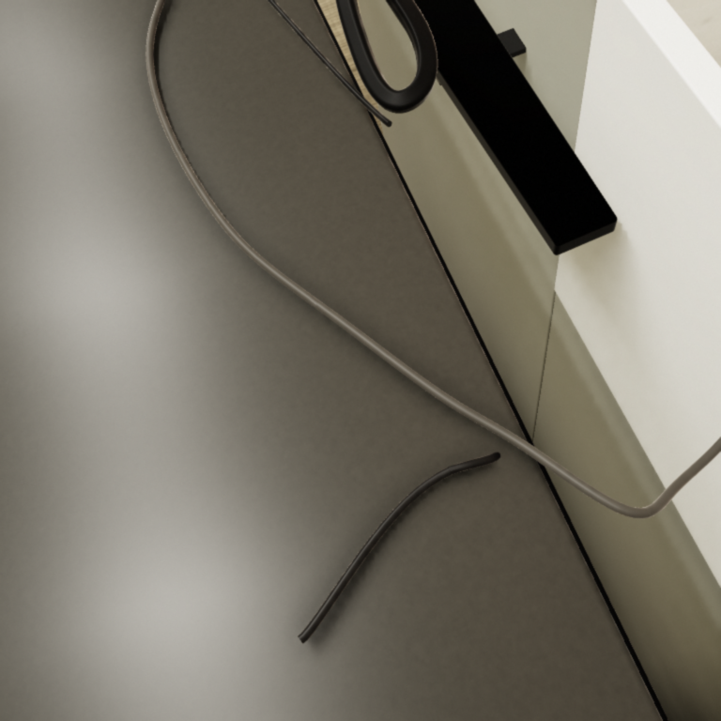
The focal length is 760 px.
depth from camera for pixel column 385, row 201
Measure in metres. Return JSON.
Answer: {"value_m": 0.326}
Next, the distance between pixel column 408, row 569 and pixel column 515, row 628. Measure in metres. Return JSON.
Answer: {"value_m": 0.040}
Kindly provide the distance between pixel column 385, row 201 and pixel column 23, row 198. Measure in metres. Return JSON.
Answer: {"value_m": 0.172}
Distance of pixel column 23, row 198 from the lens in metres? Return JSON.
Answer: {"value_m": 0.358}
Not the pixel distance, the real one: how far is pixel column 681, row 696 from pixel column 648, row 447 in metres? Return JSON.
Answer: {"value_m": 0.342}
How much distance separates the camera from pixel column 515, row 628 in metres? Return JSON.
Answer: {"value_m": 0.248}
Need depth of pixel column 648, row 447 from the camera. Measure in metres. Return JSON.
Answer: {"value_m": 0.516}
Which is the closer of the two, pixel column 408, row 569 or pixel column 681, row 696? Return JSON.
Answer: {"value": "pixel column 408, row 569"}
